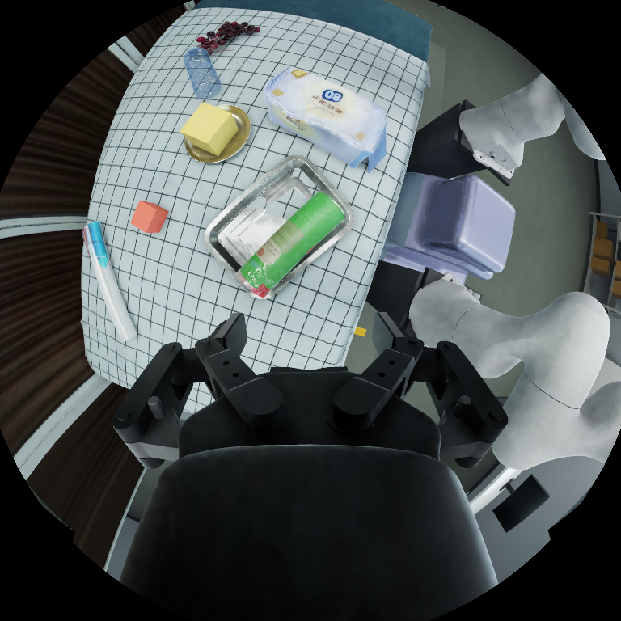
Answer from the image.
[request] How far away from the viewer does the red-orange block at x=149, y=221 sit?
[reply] 33.0 centimetres
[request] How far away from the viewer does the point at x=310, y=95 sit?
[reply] 25.0 centimetres
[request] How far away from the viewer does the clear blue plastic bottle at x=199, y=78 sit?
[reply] 24.0 centimetres
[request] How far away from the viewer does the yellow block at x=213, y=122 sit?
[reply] 27.1 centimetres
